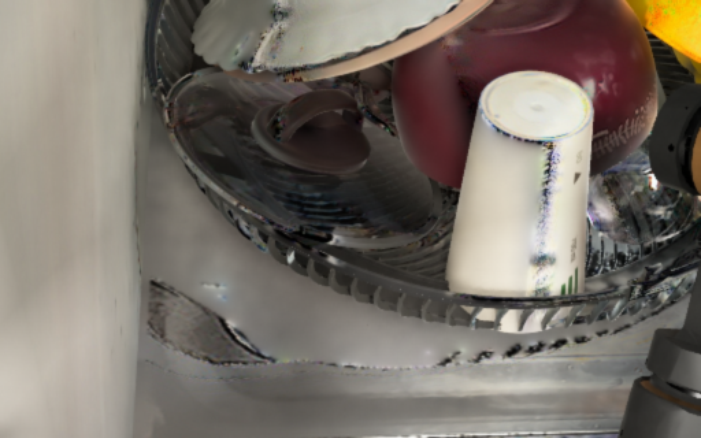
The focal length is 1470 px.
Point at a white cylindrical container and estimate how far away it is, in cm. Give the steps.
Location: (514, 253)
Edges: (462, 181), (588, 187)
Apparent span = sqrt((588 - 462)**2 + (187 - 181)**2) = 126 px
Real span ~ 7.3 cm
Depth = focal length * real span / apparent span = 1470 * 7.3 / 126 = 85.2 cm
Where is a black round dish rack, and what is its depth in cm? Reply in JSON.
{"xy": [627, 292], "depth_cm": 85.7}
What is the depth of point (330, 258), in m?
0.862
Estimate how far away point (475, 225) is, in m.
0.870
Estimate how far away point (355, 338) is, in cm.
92.3
